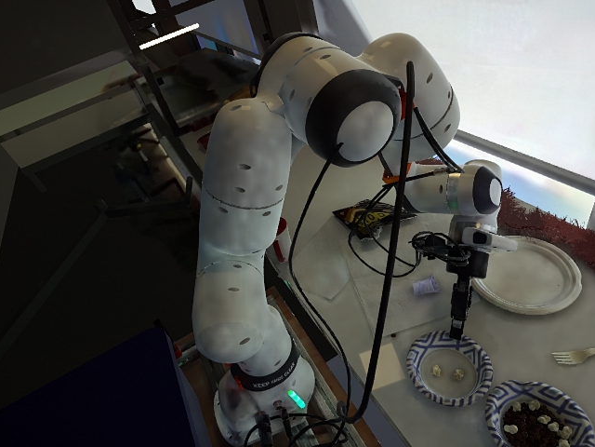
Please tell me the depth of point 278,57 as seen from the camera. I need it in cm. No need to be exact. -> Around 46 cm.
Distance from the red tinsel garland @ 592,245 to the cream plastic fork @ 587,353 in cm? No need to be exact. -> The distance is about 26 cm.
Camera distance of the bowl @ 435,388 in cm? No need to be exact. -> Around 72 cm.
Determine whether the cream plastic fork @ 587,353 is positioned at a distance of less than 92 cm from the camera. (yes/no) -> Yes.
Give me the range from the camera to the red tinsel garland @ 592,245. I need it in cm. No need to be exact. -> Its depth is about 83 cm.
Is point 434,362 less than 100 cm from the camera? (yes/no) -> Yes.
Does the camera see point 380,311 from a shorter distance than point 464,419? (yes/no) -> Yes.
